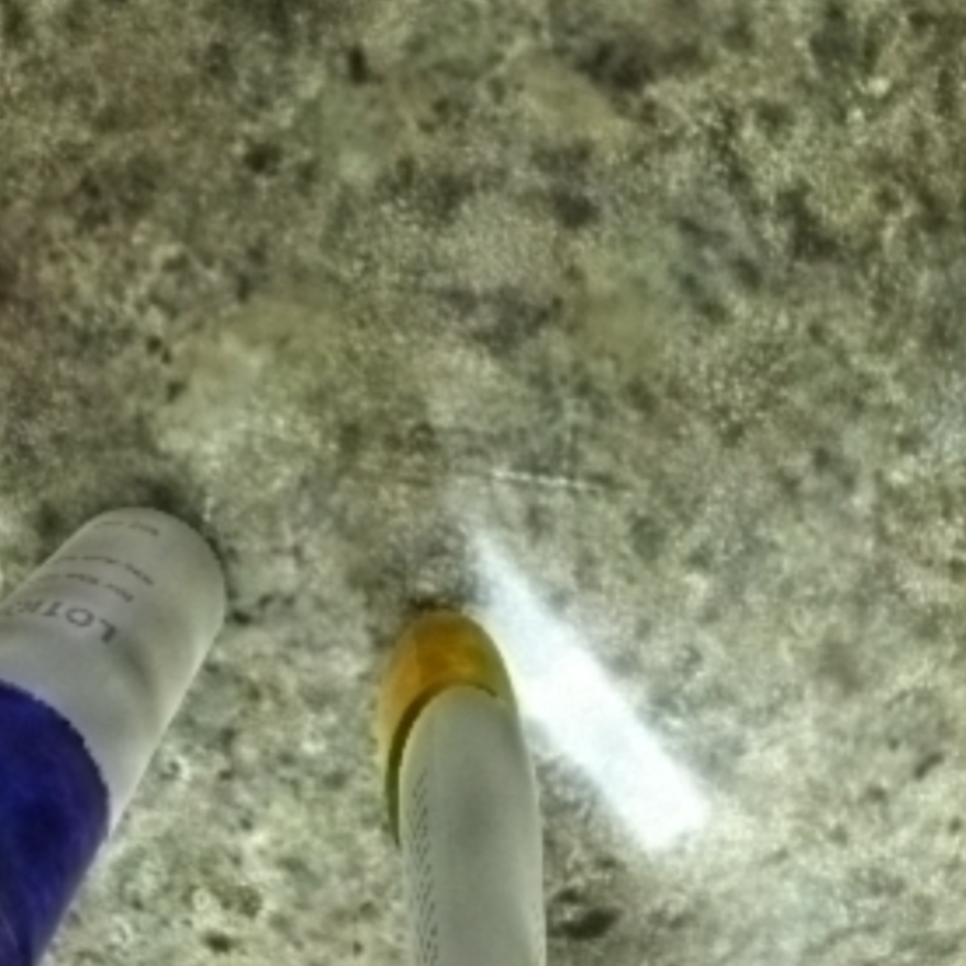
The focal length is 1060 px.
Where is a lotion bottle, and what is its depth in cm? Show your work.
Position in the image: (106, 603)
Endpoints: (7, 595), (171, 717)
Size in pixels = √((171 − 7)² + (717 − 595)²) = 204 px
Actual size ≈ 3.5 cm
Depth = focal length × actual size / size in pixels = 1060 × 3.5 / 204 = 18.2 cm
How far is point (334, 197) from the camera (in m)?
0.198
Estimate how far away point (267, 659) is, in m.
0.231
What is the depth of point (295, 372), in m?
0.210
